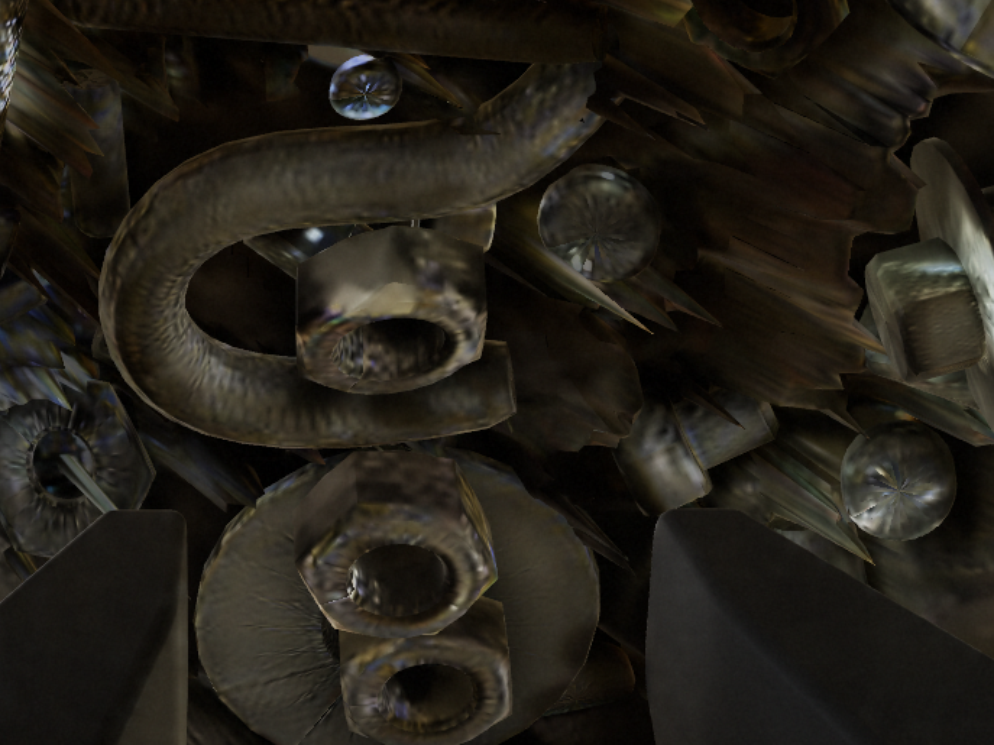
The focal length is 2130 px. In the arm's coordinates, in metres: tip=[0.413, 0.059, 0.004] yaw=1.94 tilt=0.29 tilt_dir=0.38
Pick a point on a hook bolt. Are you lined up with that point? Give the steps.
Hook bolt: at (382, 190)
Where the gripper would land: (366, 49)
Error right in the image ≈ 0.002 m
Error up in the image ≈ -0.006 m
Image right, in the arm's axes = (cos(yaw), sin(yaw)) = (cos(1.94), sin(1.94)) = (-0.361, 0.933)
Image up, in the arm's axes = (-sin(yaw), cos(yaw)) = (-0.933, -0.361)
Move = error right · image right + error up · image up = 0.002 · (-0.361, 0.933) + (-0.006) · (-0.933, -0.361) = (0.005, 0.004) m
Goal = tip + move = (0.413, 0.059) + (0.005, 0.004) = (0.418, 0.063) m
Length of the move = √(0.005² + 0.004²) = 0.006 m
Lined up (within 0.02 m)? 0.006 < 0.02, so yes
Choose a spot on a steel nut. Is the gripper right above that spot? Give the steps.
Steel nut: at (389, 514)
Where the gripper would land: (366, 49)
Error right in the image ≈ 0.003 m
Error up in the image ≈ -0.032 m
Image right, in the arm's axes = (cos(yaw), sin(yaw)) = (cos(1.94), sin(1.94)) = (-0.361, 0.933)
Image up, in the arm's axes = (-sin(yaw), cos(yaw)) = (-0.933, -0.361)
Move = error right · image right + error up · image up = 0.003 · (-0.361, 0.933) + (-0.032) · (-0.933, -0.361) = (0.029, 0.014) m
Goal = tip + move = (0.413, 0.059) + (0.029, 0.014) = (0.442, 0.073) m
Length of the move = √(0.029² + 0.014²) = 0.032 m
Lined up (within 0.02 m)? 0.032 ≥ 0.02, so no
